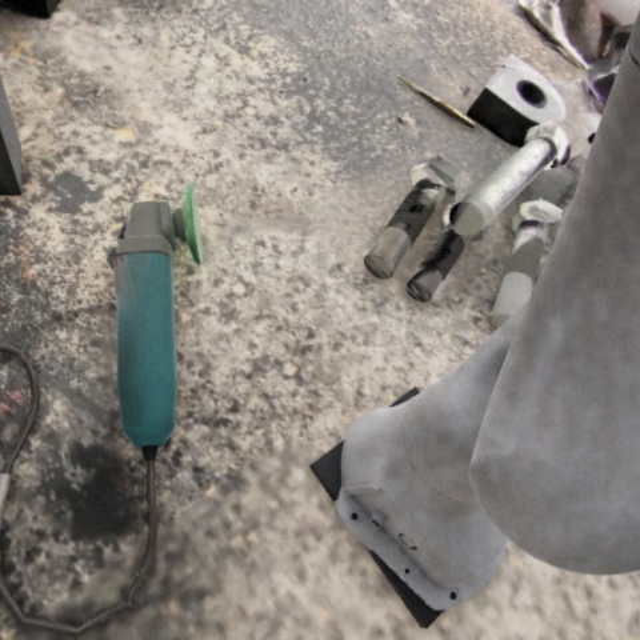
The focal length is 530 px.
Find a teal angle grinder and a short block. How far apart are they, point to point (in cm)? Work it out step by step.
Teal angle grinder: pixel (151, 382), depth ~ 54.4 cm
Short block: pixel (511, 103), depth ~ 89.5 cm
Gap across the image ~ 66.5 cm
Depth gap = 89.5 - 54.4 = 35.1 cm
Straight-line distance = sqrt(gap across the image**2 + depth gap**2) = sqrt(66.5**2 + 35.1**2) = 75.2 cm
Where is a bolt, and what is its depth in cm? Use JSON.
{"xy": [427, 272], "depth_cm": 72.4}
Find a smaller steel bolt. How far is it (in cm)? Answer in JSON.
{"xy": [388, 248], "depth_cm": 71.3}
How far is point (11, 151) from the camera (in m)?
0.61
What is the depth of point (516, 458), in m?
0.27
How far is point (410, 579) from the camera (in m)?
0.56
